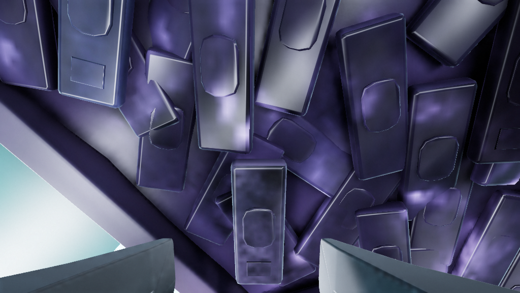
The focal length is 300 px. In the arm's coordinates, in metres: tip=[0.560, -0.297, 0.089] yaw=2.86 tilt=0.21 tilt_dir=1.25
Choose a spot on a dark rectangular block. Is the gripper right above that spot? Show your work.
Dark rectangular block: at (266, 244)
Going straight down, the gripper lands at: (248, 233)
Error right in the picture: about 0.006 m
Error up in the picture: about -0.005 m
Picture right, in the arm's axes = (cos(yaw), sin(yaw)) = (cos(2.86), sin(2.86)) = (-0.961, 0.278)
Picture up, in the arm's axes = (-sin(yaw), cos(yaw)) = (-0.278, -0.961)
Move = error right * picture right + error up * picture up = 0.006 * (-0.961, 0.278) + (-0.005) * (-0.278, -0.961) = (-0.004, 0.006) m
Target = tip + move = (0.560, -0.297) + (-0.004, 0.006) = (0.556, -0.291) m
Length of the move = sqrt((-0.004)^2 + 0.006^2) = 0.007 m
Lined up (within 0.02 m)? 0.007 < 0.02, so yes
